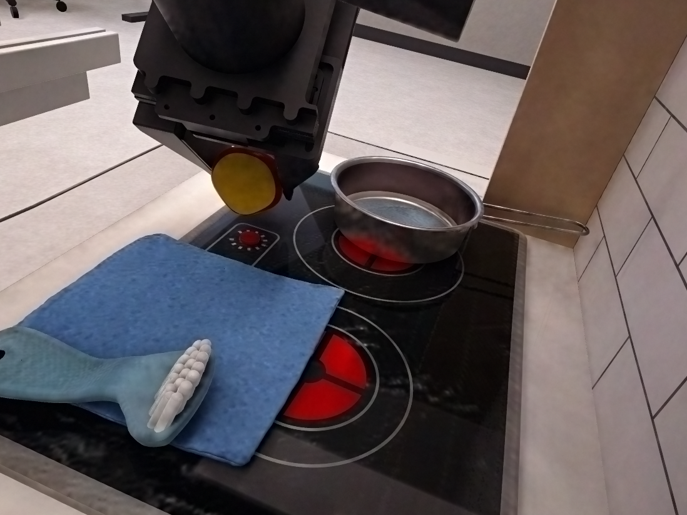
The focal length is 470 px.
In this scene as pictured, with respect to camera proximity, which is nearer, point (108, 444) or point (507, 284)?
point (108, 444)

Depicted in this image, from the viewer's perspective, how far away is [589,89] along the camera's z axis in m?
0.29

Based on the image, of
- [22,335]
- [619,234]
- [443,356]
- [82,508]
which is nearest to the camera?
[82,508]

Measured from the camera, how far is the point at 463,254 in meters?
0.31

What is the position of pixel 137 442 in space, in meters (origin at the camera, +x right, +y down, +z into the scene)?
(-0.072, 0.065, 0.165)

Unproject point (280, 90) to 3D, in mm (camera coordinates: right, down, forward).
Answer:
(-26, -69, 197)

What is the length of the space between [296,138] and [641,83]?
220 mm

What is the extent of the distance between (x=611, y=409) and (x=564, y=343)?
2.20 inches

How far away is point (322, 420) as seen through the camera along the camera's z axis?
185mm

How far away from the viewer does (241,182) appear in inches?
10.47

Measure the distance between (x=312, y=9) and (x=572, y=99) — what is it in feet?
0.61

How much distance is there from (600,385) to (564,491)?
6.2 centimetres

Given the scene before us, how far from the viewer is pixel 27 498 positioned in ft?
0.49

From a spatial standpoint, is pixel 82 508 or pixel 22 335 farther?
pixel 22 335

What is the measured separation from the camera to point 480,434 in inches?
7.54

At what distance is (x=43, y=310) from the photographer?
0.652 feet

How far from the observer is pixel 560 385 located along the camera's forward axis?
22.8 cm
